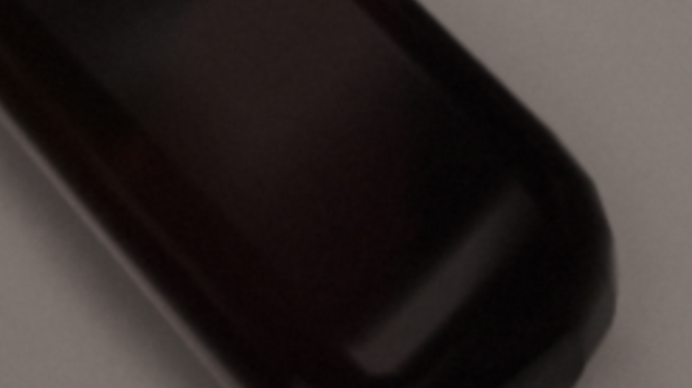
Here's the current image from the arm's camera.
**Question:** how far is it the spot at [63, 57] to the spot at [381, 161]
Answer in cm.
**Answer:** Around 3.8 cm.

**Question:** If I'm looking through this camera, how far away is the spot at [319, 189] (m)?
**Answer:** I'd say 0.155 m.

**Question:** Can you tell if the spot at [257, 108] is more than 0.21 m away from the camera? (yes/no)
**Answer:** No

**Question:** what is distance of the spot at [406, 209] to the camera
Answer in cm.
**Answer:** Its depth is about 15.2 cm.

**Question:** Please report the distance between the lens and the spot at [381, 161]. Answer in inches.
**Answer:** The depth is 6.1 in.

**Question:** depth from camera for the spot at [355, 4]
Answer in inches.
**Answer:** That's 6.5 in.

